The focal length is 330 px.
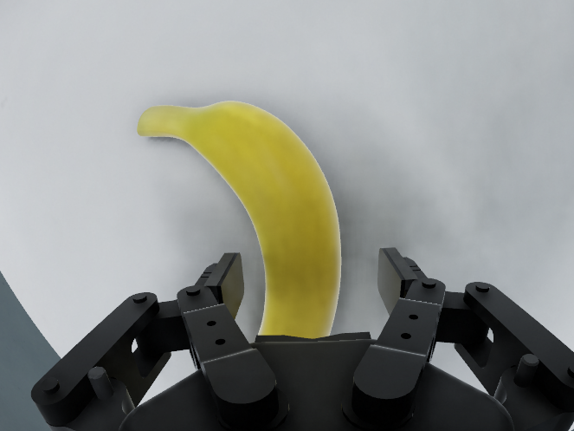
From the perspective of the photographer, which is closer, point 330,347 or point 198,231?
point 330,347

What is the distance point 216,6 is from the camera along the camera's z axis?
0.480 ft

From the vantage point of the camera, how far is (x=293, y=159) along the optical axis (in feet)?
0.44

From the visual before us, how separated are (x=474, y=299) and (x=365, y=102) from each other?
107 millimetres

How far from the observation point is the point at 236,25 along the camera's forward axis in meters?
0.15

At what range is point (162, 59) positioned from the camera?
15.4 cm

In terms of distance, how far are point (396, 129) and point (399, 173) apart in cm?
2.3

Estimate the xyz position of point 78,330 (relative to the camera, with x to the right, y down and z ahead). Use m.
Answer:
(-0.154, 0.082, 0.202)

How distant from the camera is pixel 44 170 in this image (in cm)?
17.2

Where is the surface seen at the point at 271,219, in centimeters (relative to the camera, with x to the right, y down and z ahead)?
(-0.6, 0.2, 13.6)

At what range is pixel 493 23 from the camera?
141mm

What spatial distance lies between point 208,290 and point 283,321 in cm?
5.0

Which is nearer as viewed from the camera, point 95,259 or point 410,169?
point 410,169

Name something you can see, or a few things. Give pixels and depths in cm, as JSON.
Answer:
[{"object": "yellow banana", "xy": [241, 144], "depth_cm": 13.2}]

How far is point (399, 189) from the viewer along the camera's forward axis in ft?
0.55

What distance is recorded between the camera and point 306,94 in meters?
0.16

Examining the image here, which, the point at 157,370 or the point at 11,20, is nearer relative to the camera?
the point at 157,370

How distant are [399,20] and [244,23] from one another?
7.9 cm
